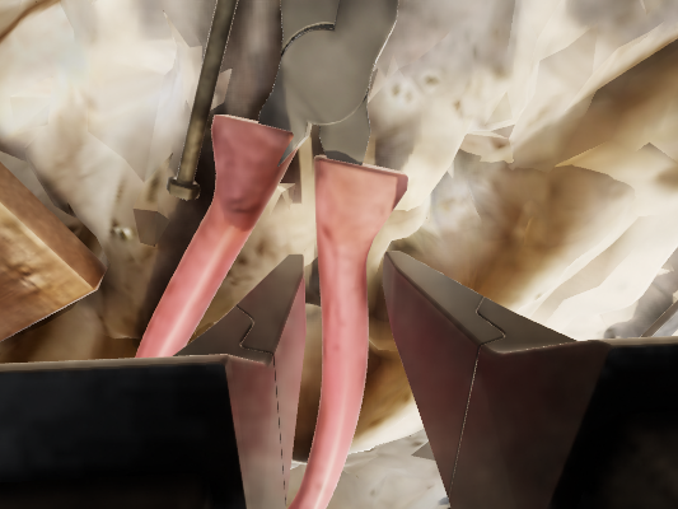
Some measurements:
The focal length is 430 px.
**Question:** Please give distance of the spot at (x=120, y=46) from the spot at (x=457, y=69). In millimeters, please.
**Answer:** approx 86 millimeters

**Question:** What's the distance to the spot at (x=120, y=46) from the camera position (millimeters)?
**Answer:** Close to 102 millimeters.

**Question:** How far back from the lens is the thin metal rod located at (x=192, y=190) (millimeters)?
**Answer:** I'd estimate 112 millimeters.

**Question:** Tell me whether the spot at (x=522, y=278) is closer to the camera than the red-handled pliers located at (x=327, y=54). Return a boolean.
**Answer:** false

**Question:** Depth-wise, which is further back, the spot at (x=238, y=48) or the spot at (x=442, y=300)?
**Answer:** The spot at (x=238, y=48) is more distant.

**Question:** I need the actual distance from the thin metal rod located at (x=192, y=190) to the red-handled pliers located at (x=327, y=54), not the on-screen one. In millimeters, please.
**Answer:** Somewhere around 49 millimeters.

**Question:** Estimate the real-world distance between the spot at (x=238, y=48) and the spot at (x=517, y=127). In millimeters, please.
**Answer:** They're about 82 millimeters apart.

